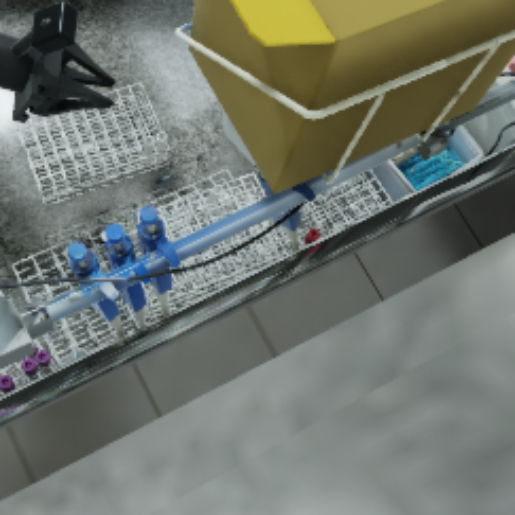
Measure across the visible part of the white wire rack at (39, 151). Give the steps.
True size ≈ 17.8 cm
Edges: (29, 164), (158, 121)
Size in the image = √((158 - 29)² + (164 - 121)²) = 136 px
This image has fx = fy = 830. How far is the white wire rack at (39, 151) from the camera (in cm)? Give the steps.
Depth = focal length · true size / size in the image = 830 · 17.8 / 136 = 108.6 cm
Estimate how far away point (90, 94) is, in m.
0.91
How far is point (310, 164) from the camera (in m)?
0.71
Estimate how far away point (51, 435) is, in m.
1.83
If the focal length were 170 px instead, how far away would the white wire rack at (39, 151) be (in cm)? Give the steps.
Depth = focal length · true size / size in the image = 170 · 17.8 / 136 = 22.2 cm
